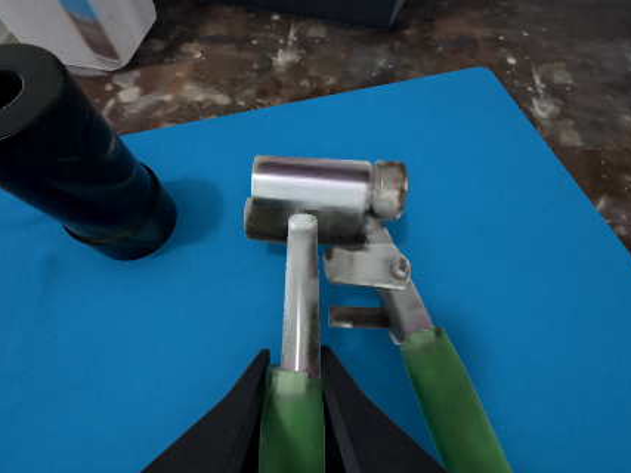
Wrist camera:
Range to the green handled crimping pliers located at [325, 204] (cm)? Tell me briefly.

Estimated at 11.2 cm.

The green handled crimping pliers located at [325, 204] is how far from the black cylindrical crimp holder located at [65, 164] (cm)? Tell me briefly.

8.4 cm

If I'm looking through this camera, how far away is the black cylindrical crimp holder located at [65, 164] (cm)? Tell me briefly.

Its depth is about 8.0 cm.

